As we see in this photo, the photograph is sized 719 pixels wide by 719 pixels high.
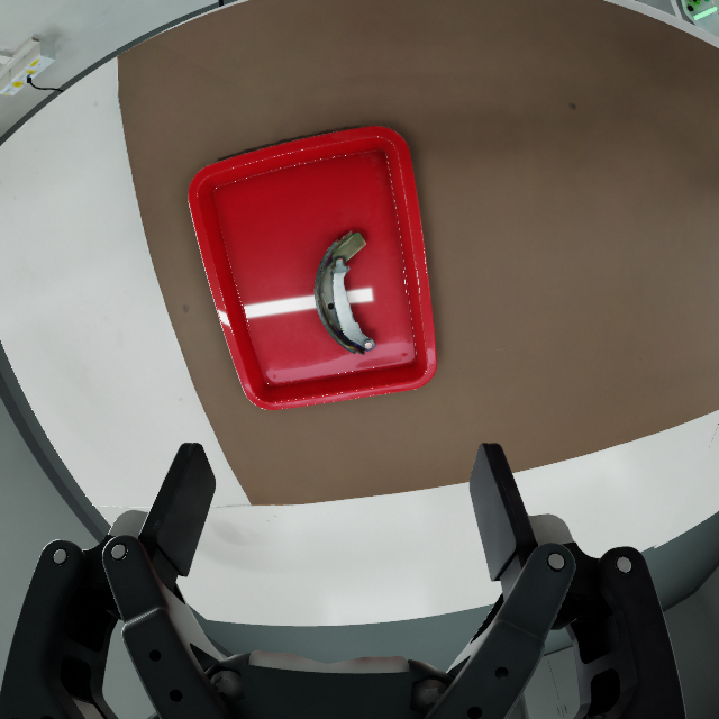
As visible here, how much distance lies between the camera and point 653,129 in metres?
0.33

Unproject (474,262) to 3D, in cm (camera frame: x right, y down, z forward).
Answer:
(14.8, -12.5, 43.1)

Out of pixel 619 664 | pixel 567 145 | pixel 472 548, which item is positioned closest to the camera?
pixel 619 664

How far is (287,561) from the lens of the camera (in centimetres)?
71.0

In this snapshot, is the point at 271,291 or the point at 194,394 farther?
the point at 194,394

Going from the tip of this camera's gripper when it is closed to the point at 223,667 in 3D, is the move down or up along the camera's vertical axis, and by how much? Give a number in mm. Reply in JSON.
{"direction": "down", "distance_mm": 33}

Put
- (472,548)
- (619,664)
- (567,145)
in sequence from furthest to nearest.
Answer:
(472,548) > (567,145) > (619,664)

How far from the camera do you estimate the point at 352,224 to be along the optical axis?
1.339ft

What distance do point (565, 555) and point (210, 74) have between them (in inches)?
20.89

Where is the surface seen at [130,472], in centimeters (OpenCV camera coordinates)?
(-46.8, 23.1, 60.0)

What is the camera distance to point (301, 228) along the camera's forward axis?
16.13 inches

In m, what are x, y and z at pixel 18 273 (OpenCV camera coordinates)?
(-0.611, -0.154, 0.416)

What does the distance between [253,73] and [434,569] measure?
981 millimetres

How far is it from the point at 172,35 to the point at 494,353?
643mm

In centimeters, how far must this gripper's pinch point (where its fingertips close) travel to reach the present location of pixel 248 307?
37.5

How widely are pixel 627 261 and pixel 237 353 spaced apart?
0.58 m

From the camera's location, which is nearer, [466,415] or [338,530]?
[466,415]

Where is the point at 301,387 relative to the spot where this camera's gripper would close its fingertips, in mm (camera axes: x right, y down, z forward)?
(-74, 12, 374)

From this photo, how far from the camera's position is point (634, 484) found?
63.2 cm

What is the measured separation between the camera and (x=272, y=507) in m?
0.62

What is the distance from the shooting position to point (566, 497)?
63.0cm

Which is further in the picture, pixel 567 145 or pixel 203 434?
pixel 203 434

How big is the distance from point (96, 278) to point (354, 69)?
1.528ft

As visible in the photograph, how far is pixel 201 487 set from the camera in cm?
9.9

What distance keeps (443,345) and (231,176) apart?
0.35m

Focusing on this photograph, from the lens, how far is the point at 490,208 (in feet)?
1.31

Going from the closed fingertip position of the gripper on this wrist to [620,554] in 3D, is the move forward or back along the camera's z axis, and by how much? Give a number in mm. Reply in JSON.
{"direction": "back", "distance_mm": 59}
